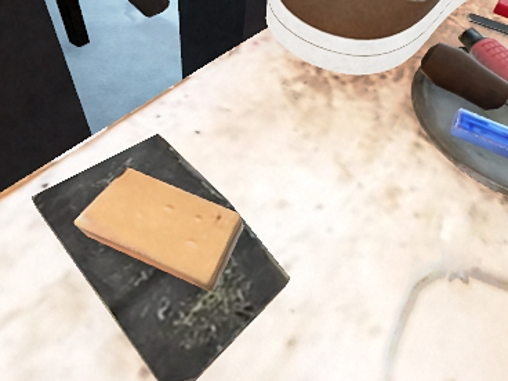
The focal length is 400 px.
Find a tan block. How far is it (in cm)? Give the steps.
Position in the image: (147, 231)
Endpoints: (99, 195), (230, 255)
Span in the image = sqrt((230 - 99)^2 + (255 - 195)^2) = 144 px
Physical span ≈ 6.3 cm
Distance = focal length * physical span / span in the image = 400 * 6.3 / 144 = 17.5 cm
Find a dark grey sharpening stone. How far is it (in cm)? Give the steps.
Position in the image: (191, 343)
Endpoints: (99, 298), (231, 205)
Span in the image = sqrt((231 - 99)^2 + (298 - 205)^2) = 161 px
Physical span ≈ 6.9 cm
Distance = focal length * physical span / span in the image = 400 * 6.9 / 161 = 17.1 cm
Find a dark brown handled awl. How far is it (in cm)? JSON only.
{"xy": [452, 60], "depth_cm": 25.5}
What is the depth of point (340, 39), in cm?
25.1
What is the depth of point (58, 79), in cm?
38.3
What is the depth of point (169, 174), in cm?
20.3
